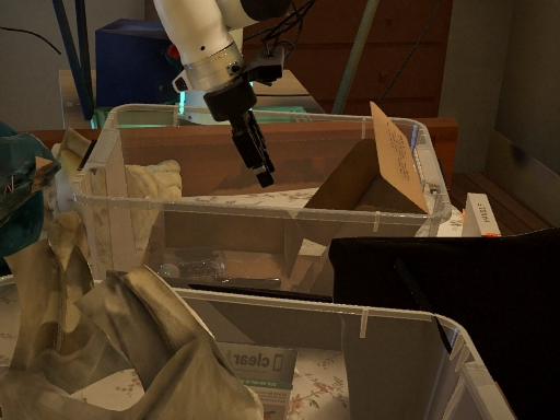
What's the depth to the surface at column 461, row 251 (centimetres)? Return JSON.
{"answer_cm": 123}

When you look at this picture and think about how far things are from the camera, which would you say is nearer, the surface at column 359, row 20 or the surface at column 360, row 249? Return JSON.
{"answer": "surface at column 360, row 249"}

Which one is more in the foreground, the surface at column 365, row 12 or the surface at column 244, row 413? Return JSON.
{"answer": "surface at column 244, row 413"}

Distance from the surface at column 360, row 249 to the surface at column 365, row 12 (centimetres)? Return JSON.
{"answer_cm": 117}

60 centimetres: is the surface at column 178, row 310 farther than that from the camera? Return JSON.
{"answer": true}

So how far is the surface at column 244, row 413 from the surface at column 178, row 310 (centimetres)? Return JSON.
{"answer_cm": 12}

